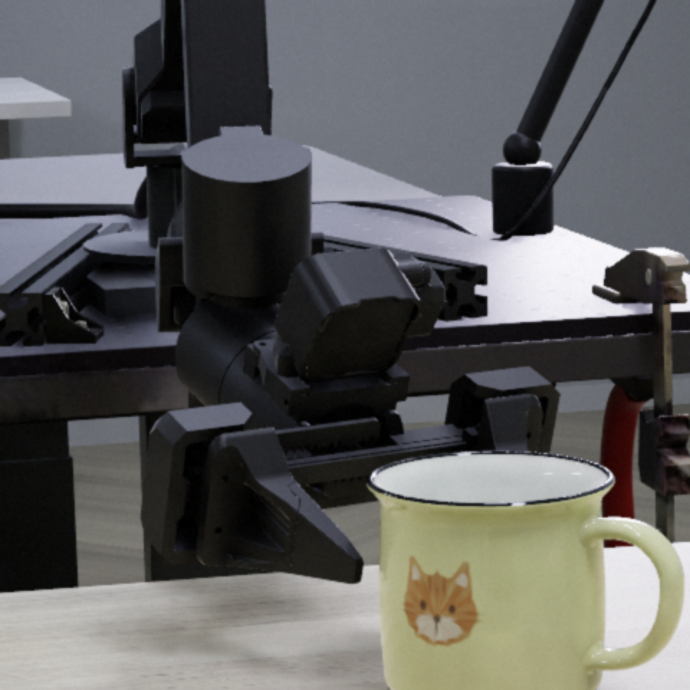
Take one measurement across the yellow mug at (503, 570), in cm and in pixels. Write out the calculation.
Real span ~ 11.5 cm
Endpoints: (379, 570), (682, 570)
Span in the image = 682 - 379 = 303 px
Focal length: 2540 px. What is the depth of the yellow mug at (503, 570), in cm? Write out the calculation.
Distance = focal length * real span / span in the image = 2540 * 11.5 / 303 = 96.4 cm
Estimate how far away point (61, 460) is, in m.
2.515
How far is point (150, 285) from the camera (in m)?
1.496
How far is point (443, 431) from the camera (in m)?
1.101
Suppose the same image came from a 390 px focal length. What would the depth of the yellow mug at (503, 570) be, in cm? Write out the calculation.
Distance = focal length * real span / span in the image = 390 * 11.5 / 303 = 14.8 cm
